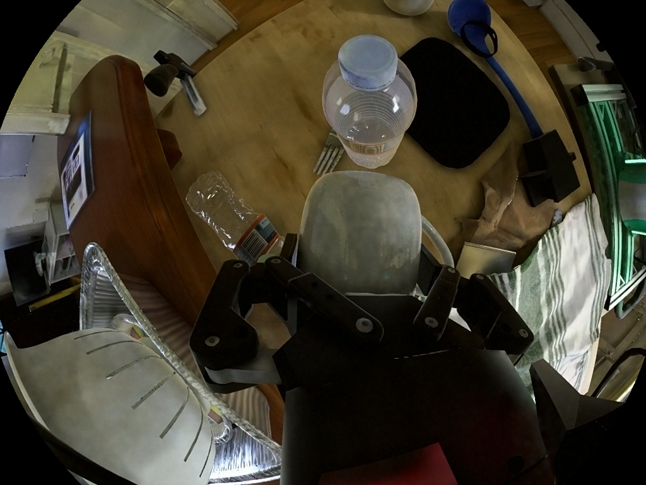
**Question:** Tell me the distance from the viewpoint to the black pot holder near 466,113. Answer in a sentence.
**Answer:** The depth is 228 millimetres.

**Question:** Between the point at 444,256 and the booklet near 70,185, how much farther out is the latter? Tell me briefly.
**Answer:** 46 millimetres behind.

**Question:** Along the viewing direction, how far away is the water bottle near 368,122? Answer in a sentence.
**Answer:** I'd say 117 millimetres.

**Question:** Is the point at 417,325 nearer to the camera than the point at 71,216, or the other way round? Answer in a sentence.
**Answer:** The point at 417,325 sits closer.

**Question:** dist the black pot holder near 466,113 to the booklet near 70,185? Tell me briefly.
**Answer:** roughly 580 millimetres

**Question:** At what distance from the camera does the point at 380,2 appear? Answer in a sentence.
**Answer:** It's about 220 millimetres away.

